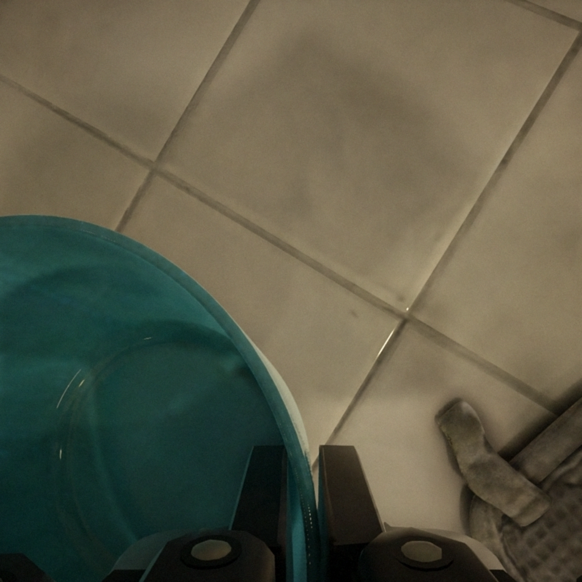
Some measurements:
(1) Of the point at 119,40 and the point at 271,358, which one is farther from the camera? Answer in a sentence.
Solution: The point at 119,40 is deeper.
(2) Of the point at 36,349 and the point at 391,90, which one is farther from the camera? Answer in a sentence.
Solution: The point at 391,90 is deeper.
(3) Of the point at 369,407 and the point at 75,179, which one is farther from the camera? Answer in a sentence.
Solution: The point at 75,179 is deeper.
